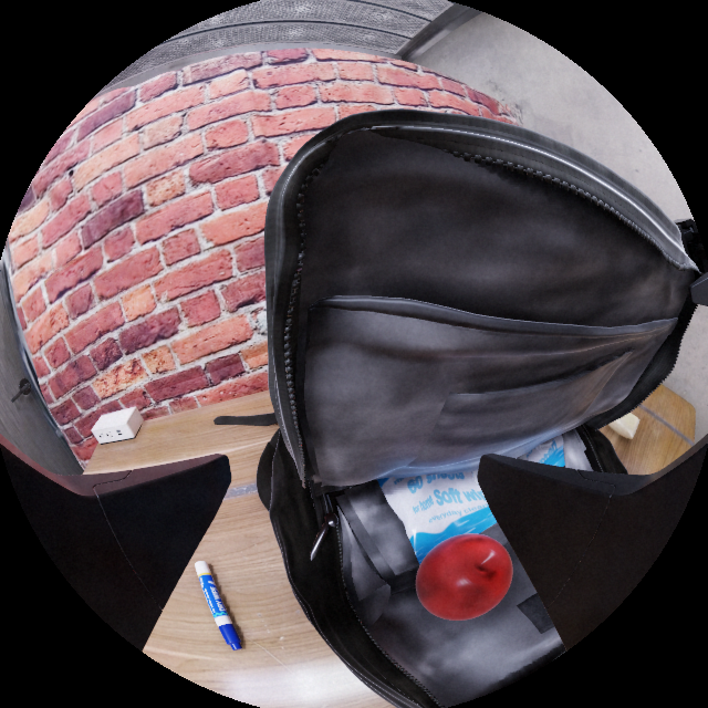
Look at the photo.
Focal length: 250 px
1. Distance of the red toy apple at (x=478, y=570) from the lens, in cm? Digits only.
11.6
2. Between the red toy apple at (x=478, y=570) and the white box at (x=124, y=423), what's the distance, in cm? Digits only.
66.2
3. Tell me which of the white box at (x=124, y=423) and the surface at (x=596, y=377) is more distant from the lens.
white box at (x=124, y=423)
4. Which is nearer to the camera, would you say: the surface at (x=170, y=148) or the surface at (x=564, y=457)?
surface at (x=564, y=457)
